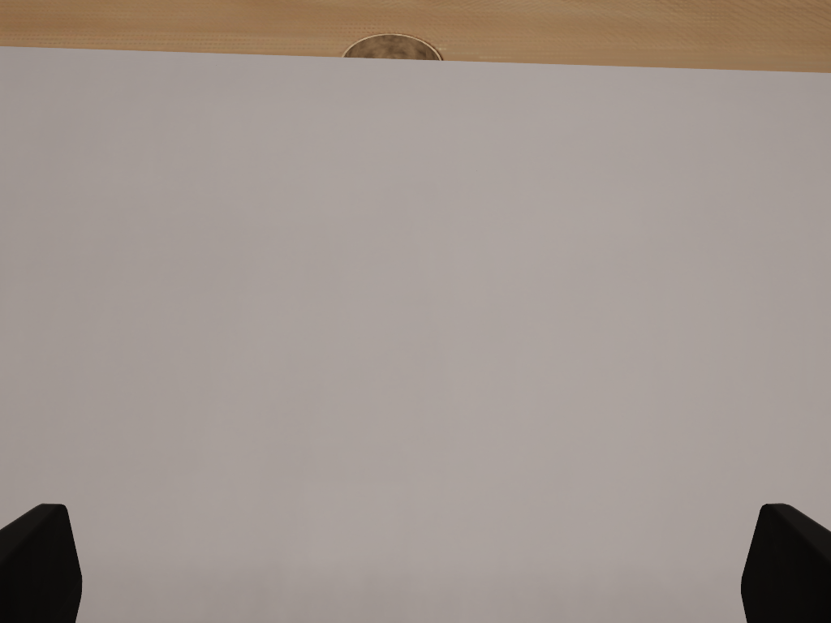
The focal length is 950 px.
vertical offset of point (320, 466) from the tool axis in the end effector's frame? down 4.3 in
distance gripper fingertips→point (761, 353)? 9.6 in
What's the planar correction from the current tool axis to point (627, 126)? right 3.4 in; down 2.0 in
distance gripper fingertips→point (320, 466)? 7.3 in
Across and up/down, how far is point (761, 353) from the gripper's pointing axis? right 4.7 in; down 3.8 in
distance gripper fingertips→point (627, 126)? 12.1 in
